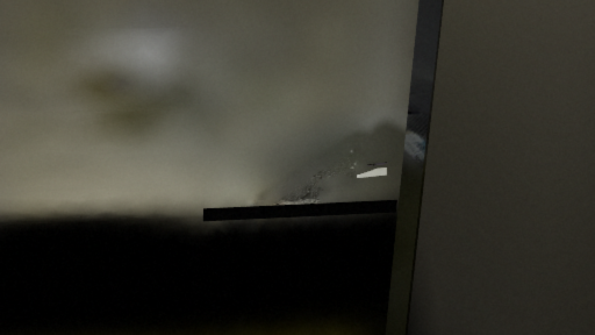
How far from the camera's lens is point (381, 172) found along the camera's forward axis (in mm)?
2905
